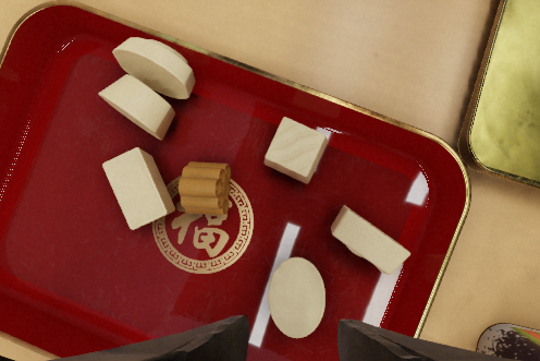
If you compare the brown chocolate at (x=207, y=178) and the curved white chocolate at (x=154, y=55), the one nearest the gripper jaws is the brown chocolate.
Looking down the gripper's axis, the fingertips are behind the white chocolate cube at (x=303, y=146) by 2.4 inches.
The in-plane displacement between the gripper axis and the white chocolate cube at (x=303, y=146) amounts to 0.2 inches to the right and 1.7 inches up.
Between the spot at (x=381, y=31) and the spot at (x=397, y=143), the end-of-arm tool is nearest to the spot at (x=397, y=143).
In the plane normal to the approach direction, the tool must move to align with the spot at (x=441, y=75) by 3.2 inches to the right and 2.9 inches up.
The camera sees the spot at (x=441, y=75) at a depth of 5.9 inches.
